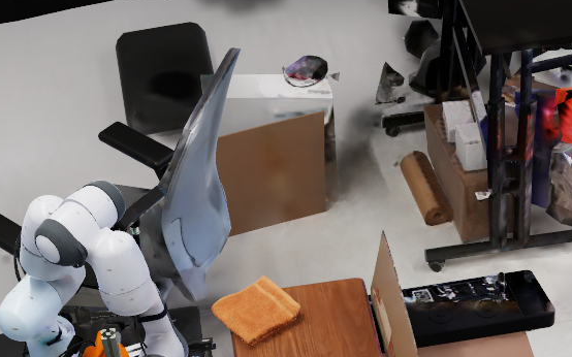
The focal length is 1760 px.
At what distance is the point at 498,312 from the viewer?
4416 millimetres

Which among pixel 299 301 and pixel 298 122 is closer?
pixel 299 301

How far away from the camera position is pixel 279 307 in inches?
171.22

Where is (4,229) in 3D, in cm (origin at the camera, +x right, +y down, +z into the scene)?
(-78.4, 14.2, 491.1)

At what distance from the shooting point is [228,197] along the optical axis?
5.668m

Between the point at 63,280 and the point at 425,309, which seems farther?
the point at 425,309

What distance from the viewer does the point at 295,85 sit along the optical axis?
18.499ft

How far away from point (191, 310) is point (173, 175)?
1.235 ft

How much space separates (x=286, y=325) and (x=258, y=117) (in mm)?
1462

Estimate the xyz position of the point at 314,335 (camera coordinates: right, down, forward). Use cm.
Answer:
(6.9, 38.5, 430.0)

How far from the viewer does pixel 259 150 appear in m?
5.594

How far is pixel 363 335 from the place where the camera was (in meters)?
4.287

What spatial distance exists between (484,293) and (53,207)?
1270 millimetres

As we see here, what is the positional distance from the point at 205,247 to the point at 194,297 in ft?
0.471

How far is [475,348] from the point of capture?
4.400 metres

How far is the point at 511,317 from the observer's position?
440.2 centimetres

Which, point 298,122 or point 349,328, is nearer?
point 349,328
